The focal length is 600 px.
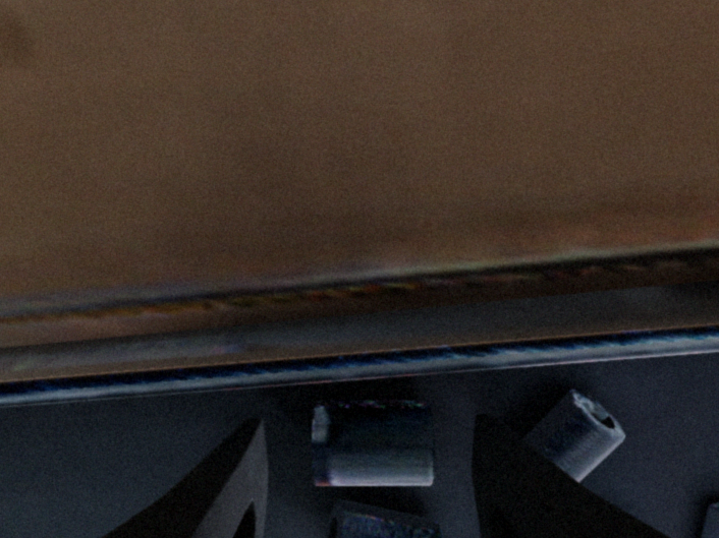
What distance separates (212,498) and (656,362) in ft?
0.287

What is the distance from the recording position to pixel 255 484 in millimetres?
100

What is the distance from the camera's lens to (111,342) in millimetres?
115

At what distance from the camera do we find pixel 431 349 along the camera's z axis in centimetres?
8.8

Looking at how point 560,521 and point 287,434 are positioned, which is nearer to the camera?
point 560,521

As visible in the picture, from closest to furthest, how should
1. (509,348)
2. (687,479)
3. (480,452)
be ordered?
(509,348), (480,452), (687,479)

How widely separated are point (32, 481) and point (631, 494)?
131 millimetres

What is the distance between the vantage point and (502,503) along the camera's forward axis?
9.1 cm

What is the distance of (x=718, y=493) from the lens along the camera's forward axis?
132 millimetres

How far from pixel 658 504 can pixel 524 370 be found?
4.9 centimetres

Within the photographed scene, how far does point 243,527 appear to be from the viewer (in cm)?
9.9

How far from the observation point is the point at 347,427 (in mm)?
109

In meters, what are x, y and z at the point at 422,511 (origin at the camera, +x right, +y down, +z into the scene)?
(0.014, 0.054, 0.134)

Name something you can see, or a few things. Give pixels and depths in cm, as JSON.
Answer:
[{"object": "dark metallic cylinder", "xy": [404, 426], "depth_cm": 10.9}]

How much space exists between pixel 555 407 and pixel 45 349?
0.099 m

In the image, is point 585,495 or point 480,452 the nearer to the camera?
point 585,495

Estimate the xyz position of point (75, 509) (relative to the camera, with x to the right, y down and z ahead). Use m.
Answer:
(-0.063, 0.054, 0.133)

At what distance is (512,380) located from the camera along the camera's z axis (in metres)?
0.119
